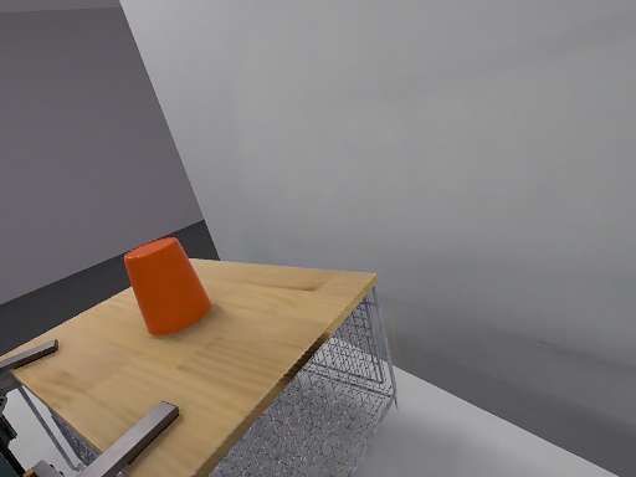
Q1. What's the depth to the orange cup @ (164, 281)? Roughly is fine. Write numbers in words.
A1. Thirty-five centimetres

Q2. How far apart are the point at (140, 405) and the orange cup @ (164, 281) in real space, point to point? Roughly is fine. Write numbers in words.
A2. Twelve centimetres

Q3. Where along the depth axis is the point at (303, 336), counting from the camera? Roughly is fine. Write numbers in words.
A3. Thirty-one centimetres

